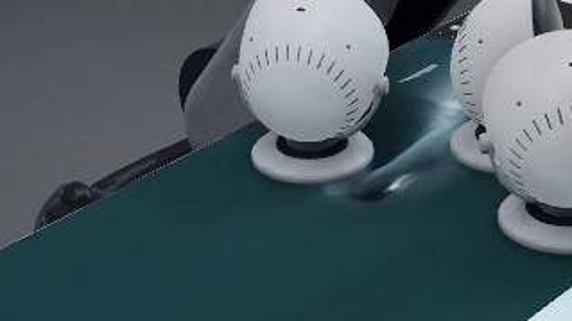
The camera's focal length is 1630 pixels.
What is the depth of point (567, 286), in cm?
110.0
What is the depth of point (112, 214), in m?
1.22
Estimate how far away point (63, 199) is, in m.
2.05
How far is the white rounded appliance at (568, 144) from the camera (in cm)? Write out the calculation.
Actual span ≈ 15.6 cm
Opposite edges: (568, 30), (568, 254)
Span in the image = 254 - 30 = 224 px
Depth = focal length × actual span / span in the image = 1630 × 15.6 / 224 = 113.5 cm
